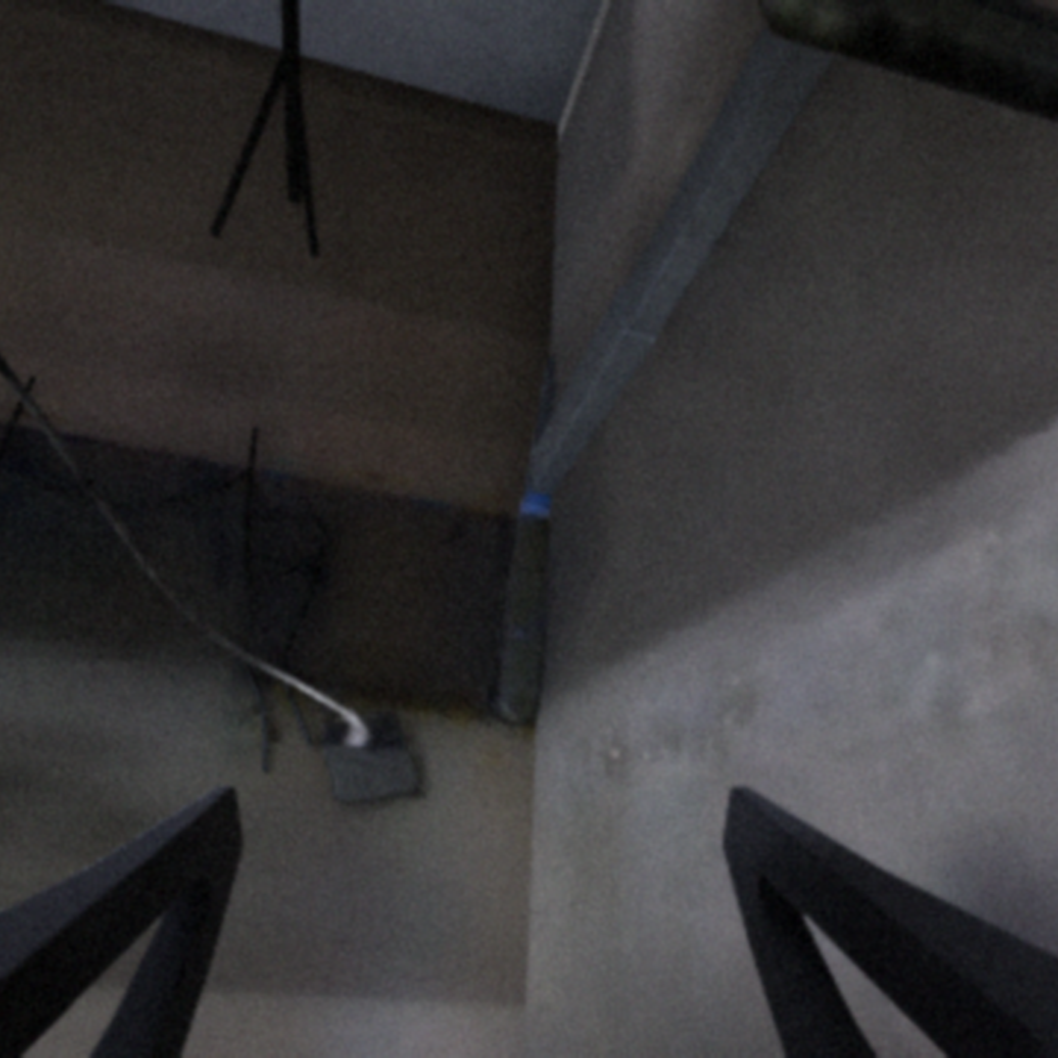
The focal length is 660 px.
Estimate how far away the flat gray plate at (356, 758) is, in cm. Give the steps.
Real size ≈ 9.8 cm
Opposite edges: (326, 765), (407, 749)
Apparent size = √((407 - 326)² + (765 - 749)²) = 83 px
Distance from the camera = focal length × real size / apparent size = 660 × 9.8 / 83 = 77.9 cm
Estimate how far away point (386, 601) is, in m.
0.939
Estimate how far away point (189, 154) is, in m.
1.261
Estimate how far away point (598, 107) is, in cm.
122.5
